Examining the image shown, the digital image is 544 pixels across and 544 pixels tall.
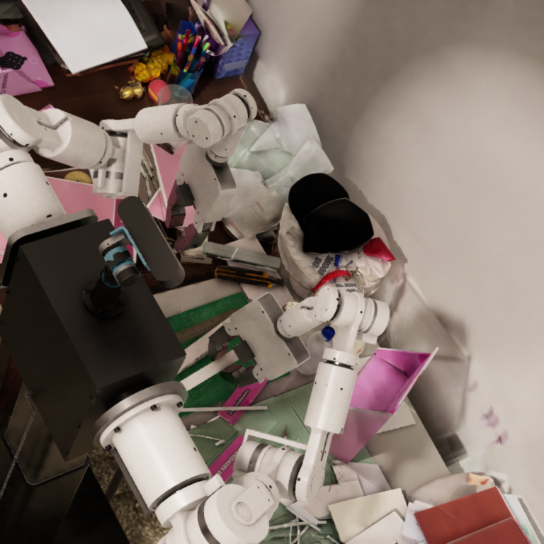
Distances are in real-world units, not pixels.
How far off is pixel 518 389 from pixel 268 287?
23.98 inches

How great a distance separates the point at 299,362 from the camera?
8.260 feet

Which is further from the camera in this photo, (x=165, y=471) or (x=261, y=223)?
(x=261, y=223)

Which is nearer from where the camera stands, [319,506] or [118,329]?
[118,329]

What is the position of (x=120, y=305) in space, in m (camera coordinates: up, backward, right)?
(-0.055, -2.120, -0.246)

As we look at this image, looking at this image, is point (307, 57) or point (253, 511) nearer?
point (253, 511)

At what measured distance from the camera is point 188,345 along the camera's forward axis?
9.283ft

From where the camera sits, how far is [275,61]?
3.21 metres

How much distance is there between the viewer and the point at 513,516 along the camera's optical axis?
2.78 metres

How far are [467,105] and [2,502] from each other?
1.26 meters

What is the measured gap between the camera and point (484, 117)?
8.605 ft

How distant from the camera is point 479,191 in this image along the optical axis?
106.15 inches

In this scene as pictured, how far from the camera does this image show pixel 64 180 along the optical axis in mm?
2916

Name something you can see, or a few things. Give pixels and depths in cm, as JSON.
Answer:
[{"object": "green cutting mat", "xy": [196, 314], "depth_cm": 287.7}, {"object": "black cap", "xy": [338, 216], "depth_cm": 281.5}]

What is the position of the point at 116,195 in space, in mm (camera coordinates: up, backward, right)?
(153, -2610, -311)

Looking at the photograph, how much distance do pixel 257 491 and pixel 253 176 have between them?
1.13 m

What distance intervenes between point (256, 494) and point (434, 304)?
99.6cm

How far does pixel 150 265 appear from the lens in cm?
199.7
